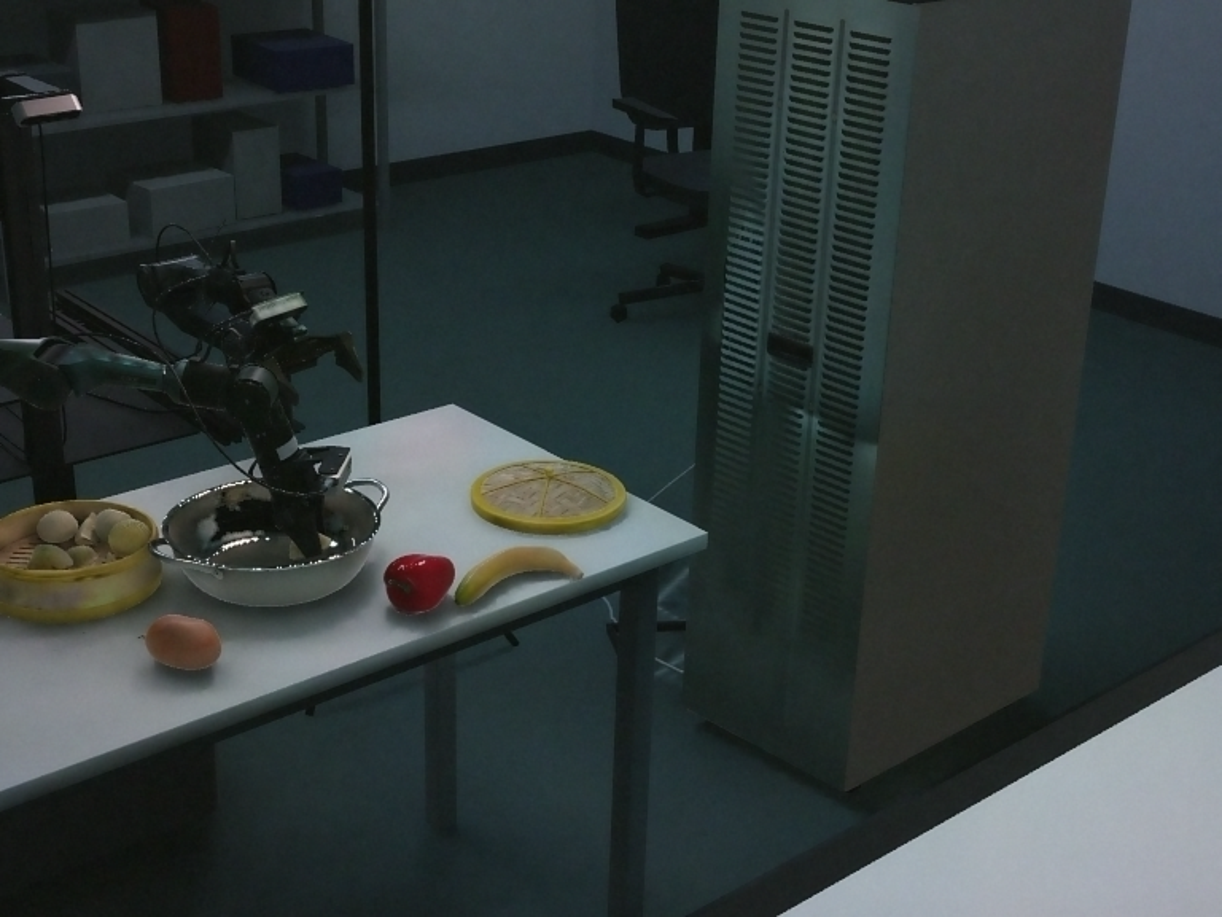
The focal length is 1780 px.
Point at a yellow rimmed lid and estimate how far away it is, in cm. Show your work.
Position in the image: (587, 491)
Opposite edges: (470, 497), (626, 497)
Apparent span = 626 − 470 = 156 px
Real span ≈ 22.0 cm
Distance = focal length × real span / apparent span = 1780 × 22.0 / 156 = 251.0 cm
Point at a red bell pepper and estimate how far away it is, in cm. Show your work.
Position in the image: (417, 596)
Opposite edges: (385, 584), (453, 584)
Apparent span = 453 − 385 = 68 px
Real span ≈ 8.5 cm
Distance = focal length × real span / apparent span = 1780 × 8.5 / 68 = 222.5 cm
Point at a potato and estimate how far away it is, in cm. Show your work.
Position in the image: (180, 639)
Opposite edges: (145, 634), (221, 650)
Apparent span = √((221 − 145)² + (650 − 634)²) = 78 px
Real span ≈ 9.0 cm
Distance = focal length × real span / apparent span = 1780 × 9.0 / 78 = 205.4 cm
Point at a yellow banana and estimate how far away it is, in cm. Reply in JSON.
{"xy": [482, 578], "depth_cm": 225.2}
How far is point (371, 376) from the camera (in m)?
3.38
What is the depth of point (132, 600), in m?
2.21
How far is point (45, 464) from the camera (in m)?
2.61
